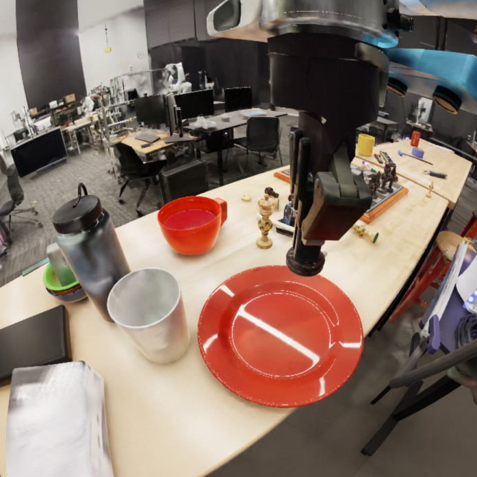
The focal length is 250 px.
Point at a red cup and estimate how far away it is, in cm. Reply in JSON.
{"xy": [179, 239], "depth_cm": 47.1}
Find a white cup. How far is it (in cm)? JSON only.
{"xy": [138, 302], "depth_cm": 34.9}
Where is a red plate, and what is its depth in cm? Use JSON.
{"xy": [263, 336], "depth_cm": 36.5}
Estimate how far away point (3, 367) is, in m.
0.258
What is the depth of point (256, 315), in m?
0.396
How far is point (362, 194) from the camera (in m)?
0.111
